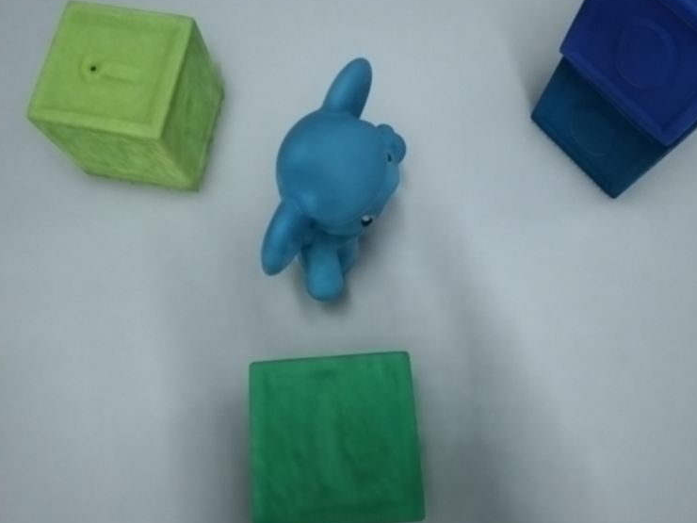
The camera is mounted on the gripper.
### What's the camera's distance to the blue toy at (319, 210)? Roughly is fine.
19 centimeters

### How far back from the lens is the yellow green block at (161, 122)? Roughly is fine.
23 centimeters

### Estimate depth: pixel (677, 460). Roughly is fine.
24 centimeters

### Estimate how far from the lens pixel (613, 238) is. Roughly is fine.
26 centimeters

